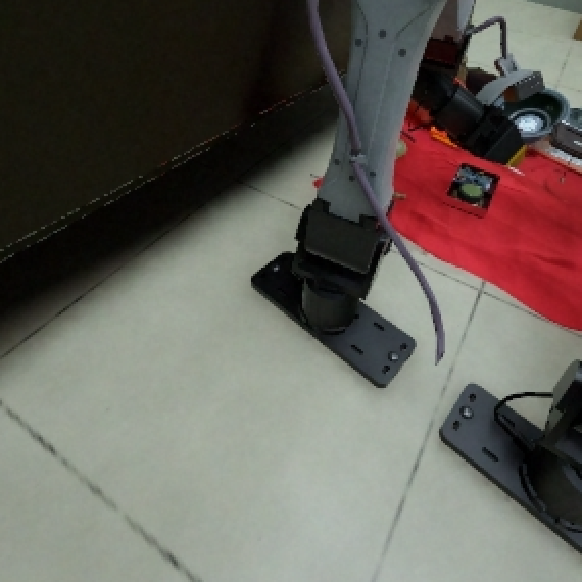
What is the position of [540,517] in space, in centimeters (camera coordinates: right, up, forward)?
(21.5, -17.9, 35.0)

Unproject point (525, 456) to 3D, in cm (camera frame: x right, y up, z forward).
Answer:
(21.9, -13.9, 37.0)

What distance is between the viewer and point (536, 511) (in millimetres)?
349

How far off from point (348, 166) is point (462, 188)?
0.356 metres

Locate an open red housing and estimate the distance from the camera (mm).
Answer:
[476,176], 632 mm

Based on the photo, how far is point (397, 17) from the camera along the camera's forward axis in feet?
0.754

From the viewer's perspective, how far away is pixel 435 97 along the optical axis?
477 millimetres

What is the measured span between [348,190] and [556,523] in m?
0.318

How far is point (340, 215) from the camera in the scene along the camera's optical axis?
0.351 metres

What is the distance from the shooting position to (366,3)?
233 millimetres

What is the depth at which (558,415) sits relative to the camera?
0.999ft

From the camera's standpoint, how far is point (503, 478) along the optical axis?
363 mm

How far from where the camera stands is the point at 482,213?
573mm
